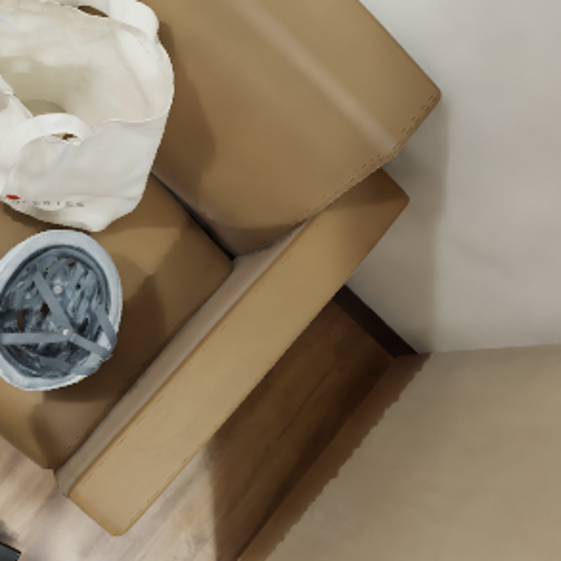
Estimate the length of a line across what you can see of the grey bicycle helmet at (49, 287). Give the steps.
True size ≈ 23.8 cm
Edges: (49, 232), (49, 388)
Size in the image = 388 - 232 = 156 px
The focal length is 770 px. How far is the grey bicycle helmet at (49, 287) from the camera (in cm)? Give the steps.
Distance from the camera = focal length · true size / size in the image = 770 · 23.8 / 156 = 117.5 cm
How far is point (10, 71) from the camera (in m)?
1.165
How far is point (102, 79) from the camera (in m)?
1.159
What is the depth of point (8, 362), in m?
1.172
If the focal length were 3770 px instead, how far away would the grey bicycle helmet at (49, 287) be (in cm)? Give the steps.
Distance from the camera = focal length · true size / size in the image = 3770 · 23.8 / 156 = 575.2 cm
